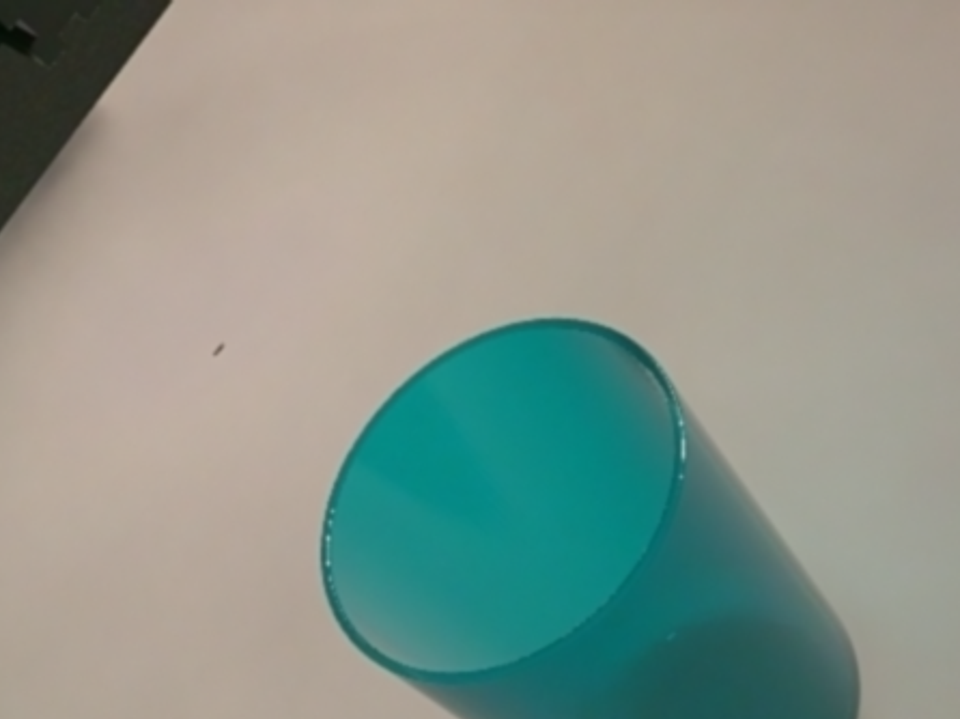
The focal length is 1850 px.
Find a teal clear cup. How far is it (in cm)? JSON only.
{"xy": [638, 573], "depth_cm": 29.0}
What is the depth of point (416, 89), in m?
0.543
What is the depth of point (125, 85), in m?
0.633
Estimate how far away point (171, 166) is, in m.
0.595
